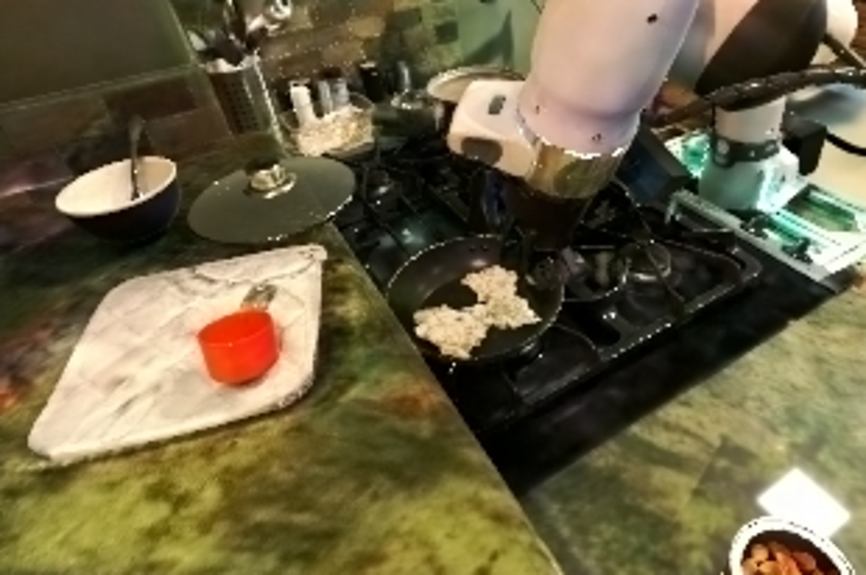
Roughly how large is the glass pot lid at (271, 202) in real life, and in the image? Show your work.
True span ≈ 18.8 cm
Endpoints: (192, 202), (348, 202)
Span in pixels = 348 − 192 = 156 px
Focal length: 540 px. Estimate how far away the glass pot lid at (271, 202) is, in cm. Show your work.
Distance from the camera = focal length × true span ÷ span in pixels = 540 × 18.8 ÷ 156 = 65.1 cm
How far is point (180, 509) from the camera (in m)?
0.35
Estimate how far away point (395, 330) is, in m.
0.47
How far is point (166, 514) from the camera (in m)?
0.35
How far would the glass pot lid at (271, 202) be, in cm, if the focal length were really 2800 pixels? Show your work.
Distance from the camera = focal length × true span ÷ span in pixels = 2800 × 18.8 ÷ 156 = 337.4 cm
